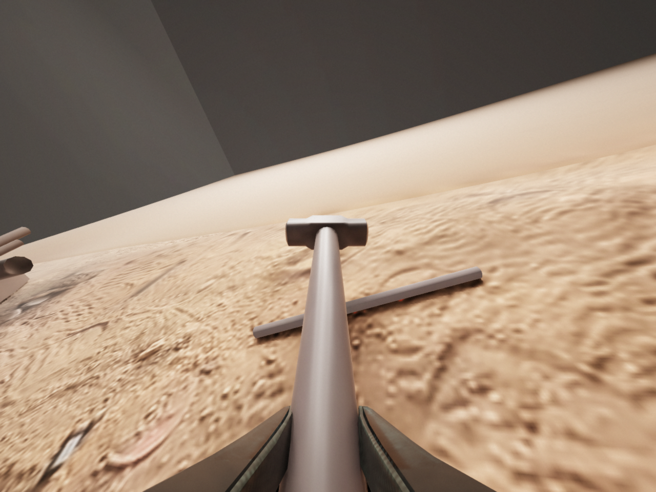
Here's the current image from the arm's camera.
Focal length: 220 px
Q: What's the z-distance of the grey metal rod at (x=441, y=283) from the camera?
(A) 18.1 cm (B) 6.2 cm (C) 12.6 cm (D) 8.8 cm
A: (A)
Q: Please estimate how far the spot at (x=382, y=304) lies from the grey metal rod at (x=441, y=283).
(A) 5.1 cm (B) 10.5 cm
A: (A)
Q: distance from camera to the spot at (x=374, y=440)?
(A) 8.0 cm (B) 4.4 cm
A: (B)
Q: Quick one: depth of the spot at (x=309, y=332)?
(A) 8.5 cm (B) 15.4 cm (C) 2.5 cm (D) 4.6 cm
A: (A)
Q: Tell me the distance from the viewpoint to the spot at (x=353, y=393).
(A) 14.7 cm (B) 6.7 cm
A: (B)
